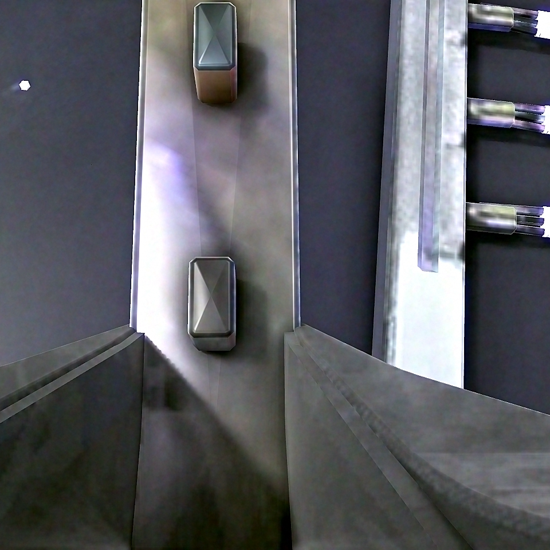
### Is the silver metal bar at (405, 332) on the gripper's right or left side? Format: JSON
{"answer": "right"}

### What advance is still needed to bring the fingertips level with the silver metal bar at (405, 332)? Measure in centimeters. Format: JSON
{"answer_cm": 4.9}

